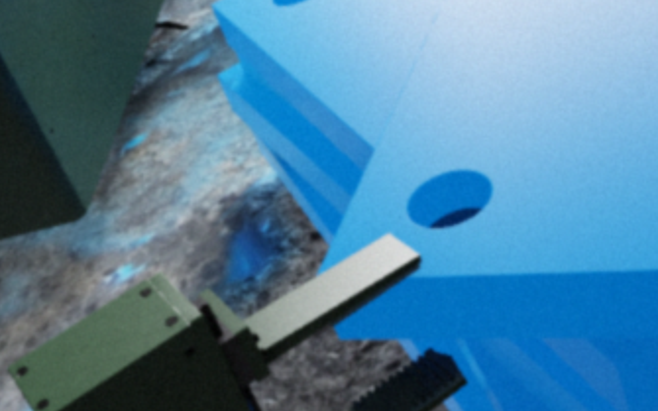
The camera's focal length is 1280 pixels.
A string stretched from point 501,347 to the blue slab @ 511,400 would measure 2.7cm.
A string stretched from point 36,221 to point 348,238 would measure 53.1cm.
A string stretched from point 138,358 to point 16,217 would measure 61.5cm.
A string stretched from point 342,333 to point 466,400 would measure 18.0cm.
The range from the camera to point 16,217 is 104.7cm.
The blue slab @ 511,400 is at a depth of 67.5cm.
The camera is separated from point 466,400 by 73.7cm.
